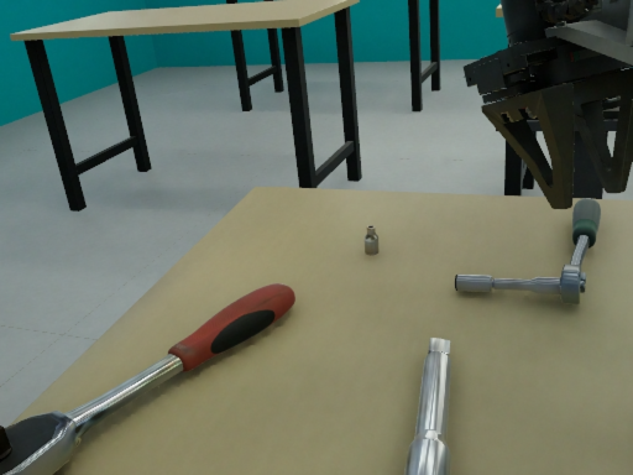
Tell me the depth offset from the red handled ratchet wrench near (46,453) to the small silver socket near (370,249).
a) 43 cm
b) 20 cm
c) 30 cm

b

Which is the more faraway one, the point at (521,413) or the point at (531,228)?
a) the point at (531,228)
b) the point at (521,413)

a

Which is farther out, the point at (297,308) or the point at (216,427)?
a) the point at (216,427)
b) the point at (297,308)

b

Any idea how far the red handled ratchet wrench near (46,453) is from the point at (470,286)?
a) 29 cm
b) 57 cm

a

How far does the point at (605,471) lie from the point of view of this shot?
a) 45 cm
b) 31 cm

b

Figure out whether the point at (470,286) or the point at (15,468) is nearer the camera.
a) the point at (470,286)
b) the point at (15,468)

b

